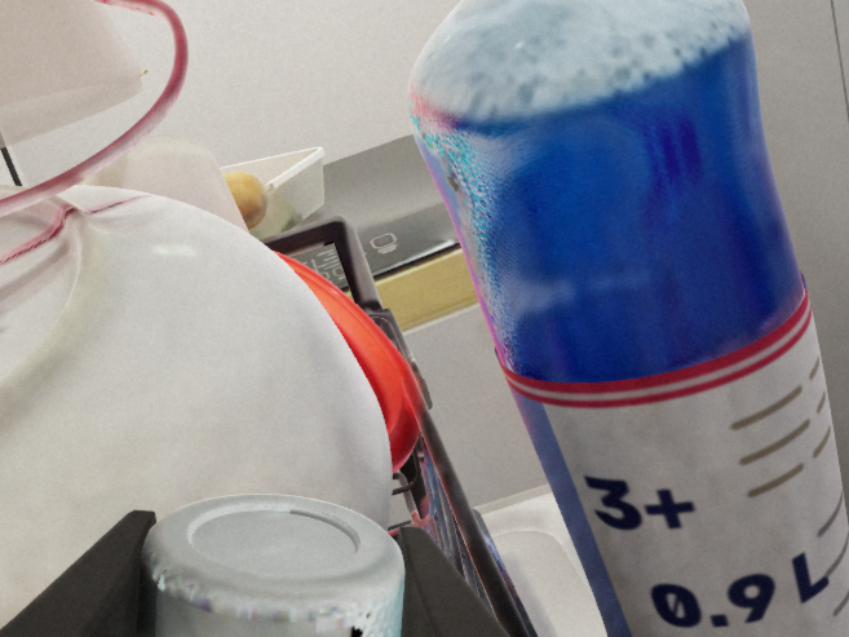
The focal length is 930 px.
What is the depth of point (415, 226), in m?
0.965
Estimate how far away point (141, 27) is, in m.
1.574
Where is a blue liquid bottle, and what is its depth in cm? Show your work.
Position in the image: (702, 361)
Edges: (545, 475), (830, 411)
Apparent span = √((830 − 545)² + (475 − 411)²) = 292 px
Physical span ≈ 6.4 cm
Depth = focal length × physical span / apparent span = 930 × 6.4 / 292 = 20.4 cm
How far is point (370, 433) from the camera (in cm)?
22.2
